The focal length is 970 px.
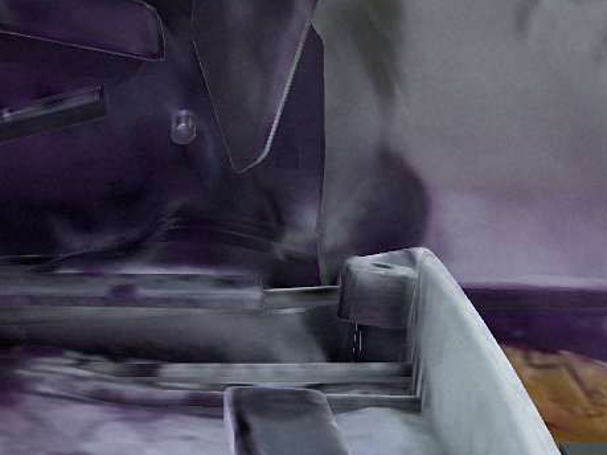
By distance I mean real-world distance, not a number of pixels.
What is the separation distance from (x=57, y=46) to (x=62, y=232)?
3.7cm

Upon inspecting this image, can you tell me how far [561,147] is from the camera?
0.185 meters

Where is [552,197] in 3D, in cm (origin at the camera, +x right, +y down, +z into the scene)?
(4.8, -0.6, 19.0)

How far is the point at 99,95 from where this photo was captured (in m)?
0.156

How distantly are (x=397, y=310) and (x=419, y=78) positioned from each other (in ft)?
0.137

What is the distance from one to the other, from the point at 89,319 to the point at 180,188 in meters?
0.029

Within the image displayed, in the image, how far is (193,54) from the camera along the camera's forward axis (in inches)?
6.38

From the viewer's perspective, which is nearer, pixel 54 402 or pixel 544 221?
pixel 54 402

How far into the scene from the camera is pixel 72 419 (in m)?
0.135

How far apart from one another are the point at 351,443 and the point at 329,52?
0.068m

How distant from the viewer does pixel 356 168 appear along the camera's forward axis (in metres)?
0.182

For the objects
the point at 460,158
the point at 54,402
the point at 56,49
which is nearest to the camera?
the point at 54,402

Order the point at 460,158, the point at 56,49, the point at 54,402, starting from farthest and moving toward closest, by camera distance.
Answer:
1. the point at 460,158
2. the point at 56,49
3. the point at 54,402

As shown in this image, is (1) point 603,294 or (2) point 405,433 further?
(1) point 603,294

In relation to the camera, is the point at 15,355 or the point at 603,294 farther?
the point at 603,294

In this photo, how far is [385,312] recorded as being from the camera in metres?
0.163

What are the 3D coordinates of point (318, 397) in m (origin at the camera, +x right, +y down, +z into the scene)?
(0.002, 0.019, 0.112)

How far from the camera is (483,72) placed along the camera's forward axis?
0.571ft

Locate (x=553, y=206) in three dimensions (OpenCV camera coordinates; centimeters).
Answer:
(4.8, -0.4, 19.0)

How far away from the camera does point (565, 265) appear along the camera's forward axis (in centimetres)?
19.2

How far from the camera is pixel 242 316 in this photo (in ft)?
0.533

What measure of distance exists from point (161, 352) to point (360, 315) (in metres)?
0.034
